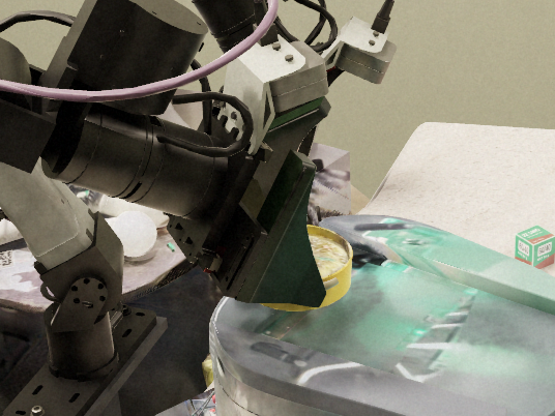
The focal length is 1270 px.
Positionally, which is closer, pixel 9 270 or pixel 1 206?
pixel 1 206

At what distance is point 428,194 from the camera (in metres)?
1.557

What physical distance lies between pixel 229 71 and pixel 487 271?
0.252 metres

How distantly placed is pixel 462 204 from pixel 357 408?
75.4 centimetres

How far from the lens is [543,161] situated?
1613mm

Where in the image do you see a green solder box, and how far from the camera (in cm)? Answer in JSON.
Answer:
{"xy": [537, 255], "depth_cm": 137.9}

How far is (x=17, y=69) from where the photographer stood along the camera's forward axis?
0.752 m

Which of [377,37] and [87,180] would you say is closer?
[87,180]

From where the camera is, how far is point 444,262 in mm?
943

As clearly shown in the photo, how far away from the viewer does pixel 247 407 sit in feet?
2.813

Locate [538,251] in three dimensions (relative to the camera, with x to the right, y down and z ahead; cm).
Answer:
(28.5, 4.8, 137.8)

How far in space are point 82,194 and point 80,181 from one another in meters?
0.845

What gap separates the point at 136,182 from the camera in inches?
30.75

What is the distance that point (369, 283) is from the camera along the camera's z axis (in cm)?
94.8

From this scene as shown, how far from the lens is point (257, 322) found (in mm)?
911

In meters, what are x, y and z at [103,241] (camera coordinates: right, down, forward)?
(-0.162, 0.031, 1.176)

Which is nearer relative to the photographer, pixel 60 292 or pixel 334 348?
pixel 334 348

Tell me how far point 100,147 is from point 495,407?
0.292m
